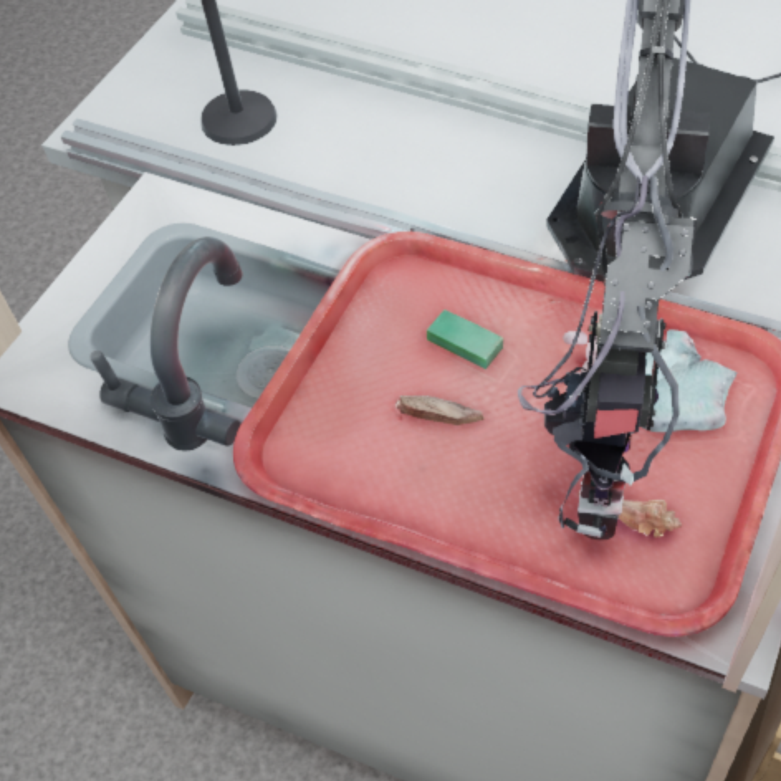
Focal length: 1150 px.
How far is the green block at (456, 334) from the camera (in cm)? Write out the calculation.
True size ≈ 6.4 cm
Opposite edges: (432, 322), (498, 355)
Apparent size = √((498 − 432)² + (355 − 322)²) = 74 px
Depth = focal length × true size / apparent size = 1150 × 6.4 / 74 = 99.5 cm
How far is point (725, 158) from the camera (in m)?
1.044
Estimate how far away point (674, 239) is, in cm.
70.8
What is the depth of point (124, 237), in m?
1.086
